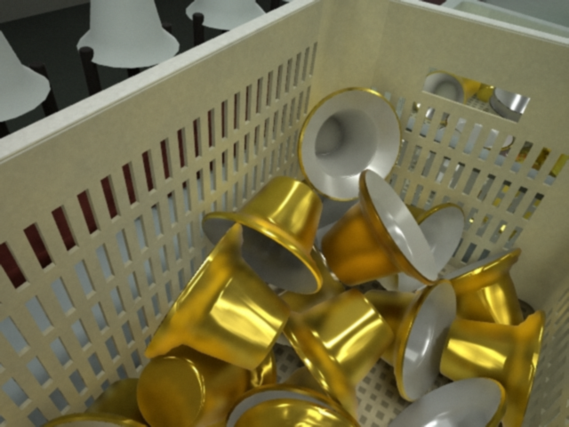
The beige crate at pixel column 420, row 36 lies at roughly 35.3 cm from the camera.
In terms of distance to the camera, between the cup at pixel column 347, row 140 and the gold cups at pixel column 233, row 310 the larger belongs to the cup.
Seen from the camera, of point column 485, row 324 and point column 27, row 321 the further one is point column 485, row 324.
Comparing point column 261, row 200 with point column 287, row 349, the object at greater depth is point column 287, row 349.
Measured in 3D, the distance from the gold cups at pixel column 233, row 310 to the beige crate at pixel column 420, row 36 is 27.1 cm.
